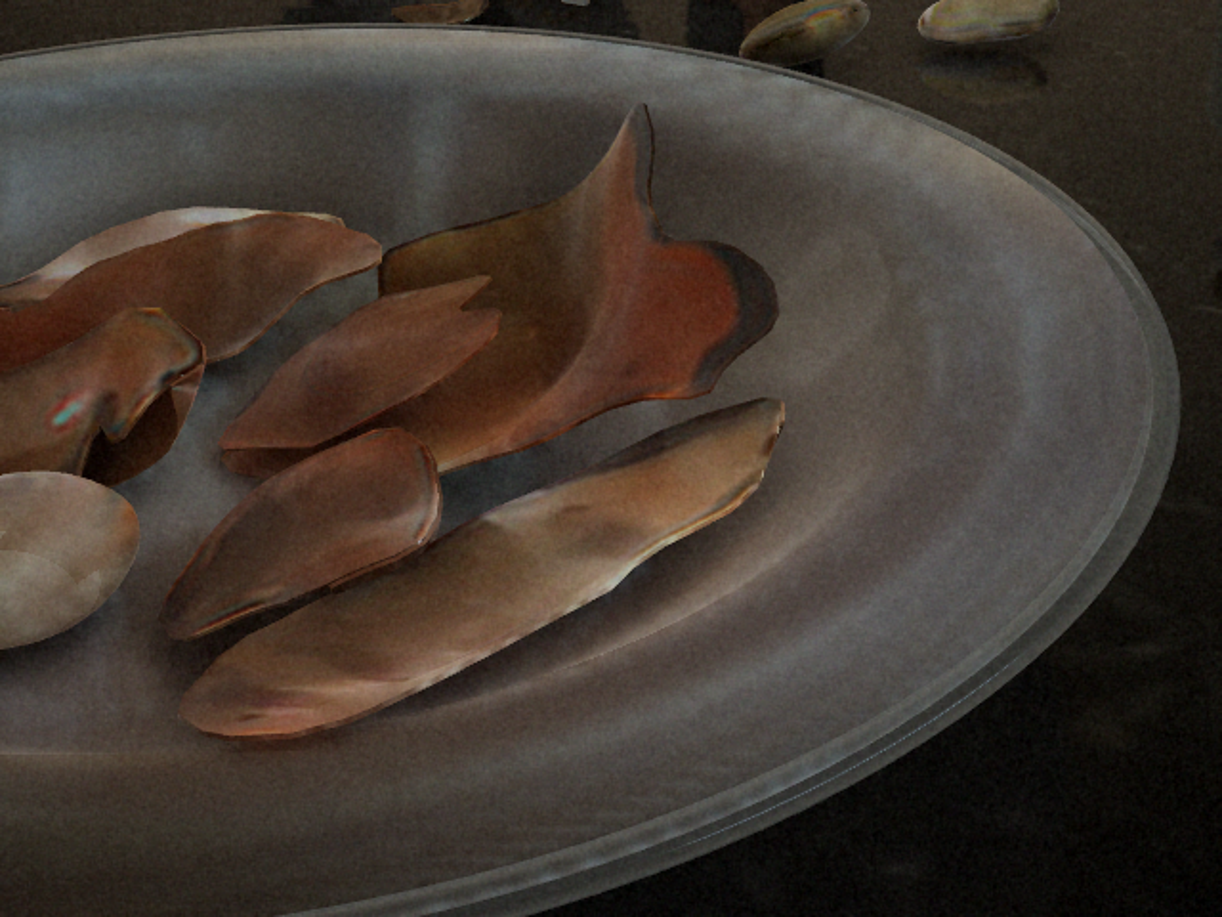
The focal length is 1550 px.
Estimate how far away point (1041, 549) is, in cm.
14.2
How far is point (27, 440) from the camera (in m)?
0.185
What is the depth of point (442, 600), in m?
0.157
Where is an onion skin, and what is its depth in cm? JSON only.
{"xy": [308, 518], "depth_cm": 17.0}
